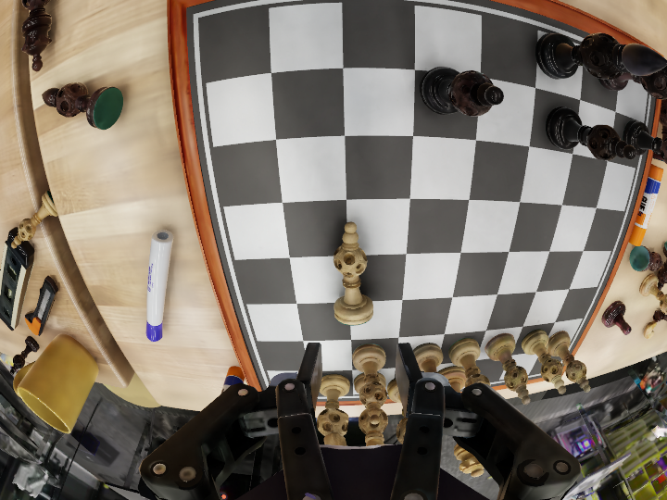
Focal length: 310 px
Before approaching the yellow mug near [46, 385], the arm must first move 347mm left and 93mm down.
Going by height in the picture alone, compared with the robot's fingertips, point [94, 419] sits lower.
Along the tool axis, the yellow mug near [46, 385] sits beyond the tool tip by 17mm.
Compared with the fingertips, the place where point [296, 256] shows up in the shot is higher.
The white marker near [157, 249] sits 165mm from the gripper's fingertips.
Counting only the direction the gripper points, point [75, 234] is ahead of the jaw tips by 61mm.
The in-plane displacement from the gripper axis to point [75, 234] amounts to 263mm left and 64mm up.
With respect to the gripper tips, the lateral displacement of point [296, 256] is 41mm left.
